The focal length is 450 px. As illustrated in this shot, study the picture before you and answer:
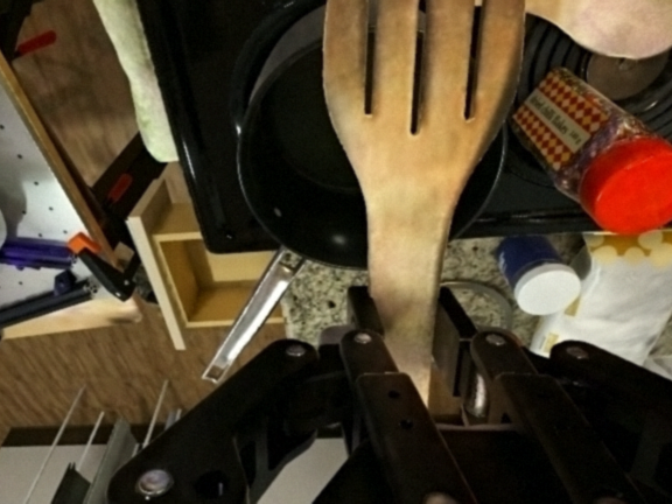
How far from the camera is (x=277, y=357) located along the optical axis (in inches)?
4.34

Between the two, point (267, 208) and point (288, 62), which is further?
point (267, 208)

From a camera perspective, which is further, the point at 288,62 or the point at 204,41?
the point at 204,41

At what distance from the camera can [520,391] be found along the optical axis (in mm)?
95

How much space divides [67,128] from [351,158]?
4.871 feet

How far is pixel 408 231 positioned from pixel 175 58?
0.30 m

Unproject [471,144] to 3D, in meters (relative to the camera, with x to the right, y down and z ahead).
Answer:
(0.041, -0.033, 0.139)

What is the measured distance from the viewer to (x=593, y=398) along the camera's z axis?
4.62 inches

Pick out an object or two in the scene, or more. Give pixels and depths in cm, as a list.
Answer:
- blue jar (518, 264): 51.1 cm
- bottle (582, 114): 31.3 cm
- wooden spatula (408, 277): 15.0 cm

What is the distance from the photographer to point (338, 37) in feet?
0.42

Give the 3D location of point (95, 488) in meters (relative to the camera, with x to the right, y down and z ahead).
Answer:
(-0.934, 0.915, 1.680)

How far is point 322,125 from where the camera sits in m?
0.39

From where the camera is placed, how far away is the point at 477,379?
12.4cm

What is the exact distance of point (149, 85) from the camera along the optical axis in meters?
0.43

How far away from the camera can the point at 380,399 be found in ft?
0.29

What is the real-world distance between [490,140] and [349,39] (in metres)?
0.05

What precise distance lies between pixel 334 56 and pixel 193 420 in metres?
0.10

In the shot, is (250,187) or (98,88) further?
(98,88)
